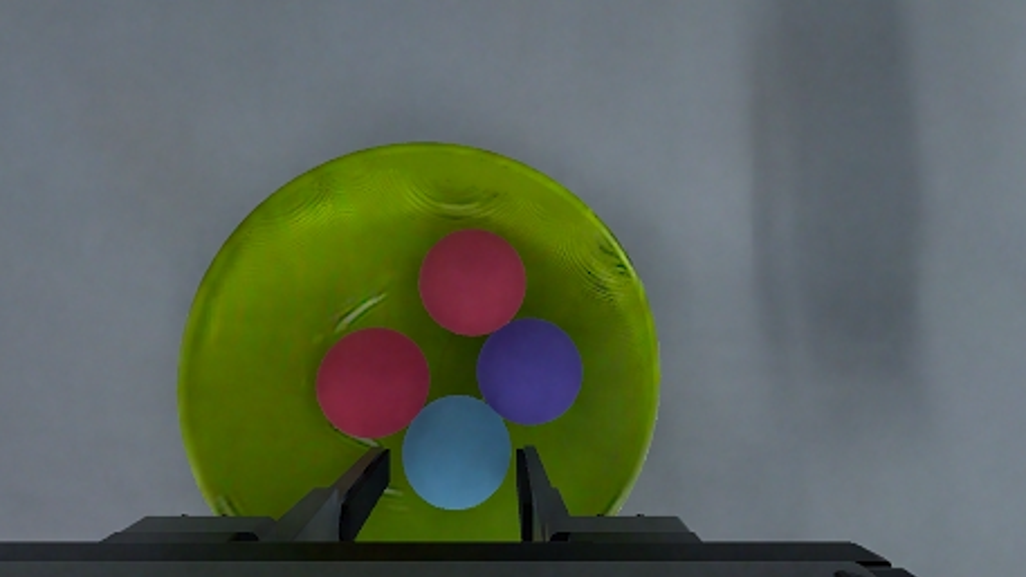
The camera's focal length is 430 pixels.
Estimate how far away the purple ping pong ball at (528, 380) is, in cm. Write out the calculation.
True size ≈ 3.6 cm
Edge pixels: (528, 319), (528, 423)
Apparent size = 423 - 319 = 104 px
Distance from the camera = focal length * true size / apparent size = 430 * 3.6 / 104 = 14.9 cm
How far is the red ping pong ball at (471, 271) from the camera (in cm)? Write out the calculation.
True size ≈ 3.7 cm
Edge pixels: (471, 229), (471, 336)
Apparent size = 336 - 229 = 107 px
Distance from the camera = focal length * true size / apparent size = 430 * 3.7 / 107 = 14.9 cm
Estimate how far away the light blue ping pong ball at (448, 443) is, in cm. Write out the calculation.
True size ≈ 3.8 cm
Edge pixels: (417, 413), (496, 491)
Apparent size = sqrt((496 - 417)^2 + (491 - 413)^2) = 111 px
Distance from the camera = focal length * true size / apparent size = 430 * 3.8 / 111 = 14.7 cm
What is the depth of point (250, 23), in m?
0.175
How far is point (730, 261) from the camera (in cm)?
20.4
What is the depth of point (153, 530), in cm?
7.9
